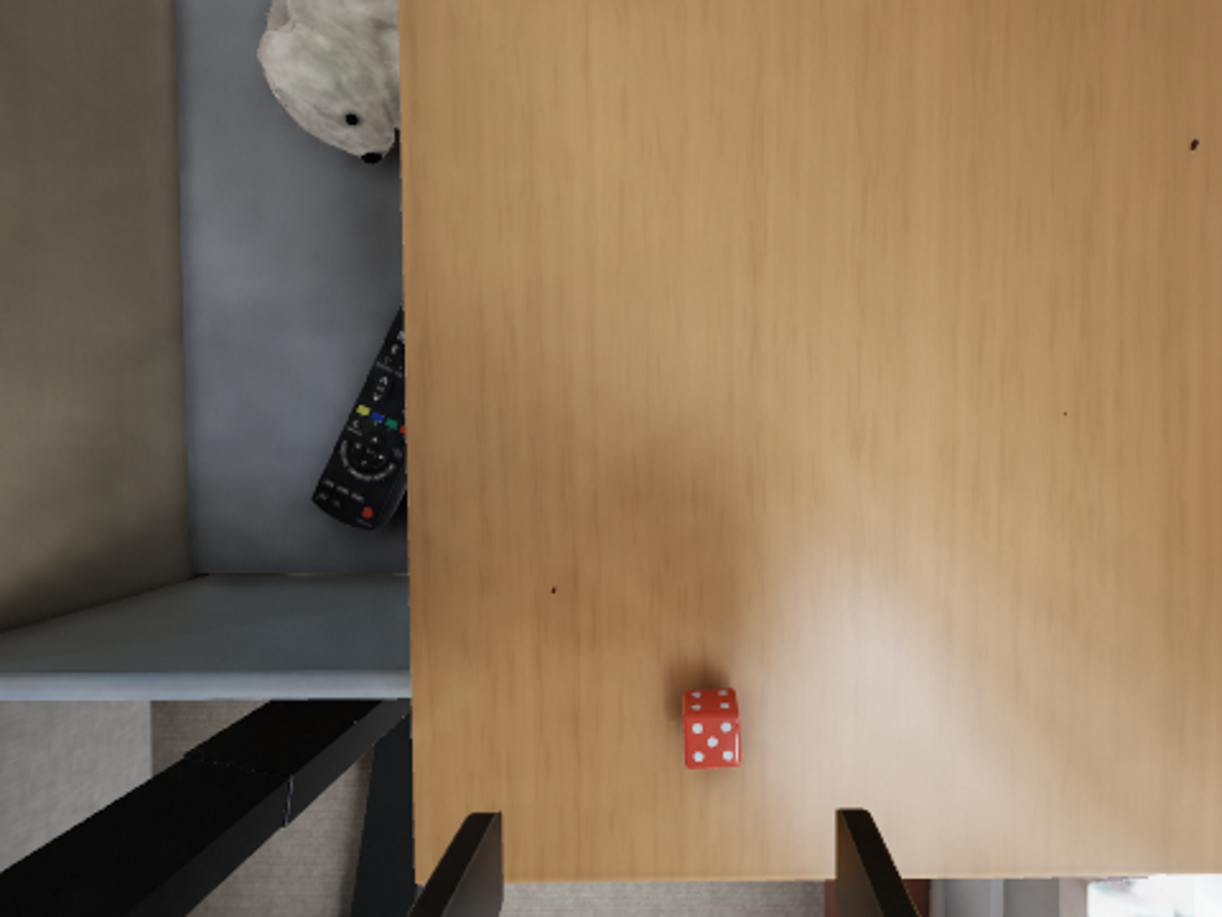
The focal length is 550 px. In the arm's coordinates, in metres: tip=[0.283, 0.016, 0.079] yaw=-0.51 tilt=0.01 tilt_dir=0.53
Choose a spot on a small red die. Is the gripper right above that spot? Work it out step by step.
Small red die: pixel (721, 747)
Spot straight below the gripper: (675, 729)
Gap right in the image: about 0.013 m
Gap up in the image: about 0.003 m
Image right, in the arm's axes = (cos(yaw), sin(yaw)) = (cos(-0.51), sin(-0.51)) = (0.873, -0.488)
Image up, in the arm's axes = (-sin(yaw), cos(yaw)) = (0.488, 0.873)
Move = gap right * image right + gap up * image up = 0.013 * (0.873, -0.488) + 0.003 * (0.488, 0.873) = (0.013, -0.004) m
Target = tip + move = (0.283, 0.016) + (0.013, -0.004) = (0.296, 0.012) m
Distance to move = sqrt(0.013^2 + (-0.004)^2) = 0.014 m
Lined up (within 0.02 m)? 0.014 < 0.02, so yes
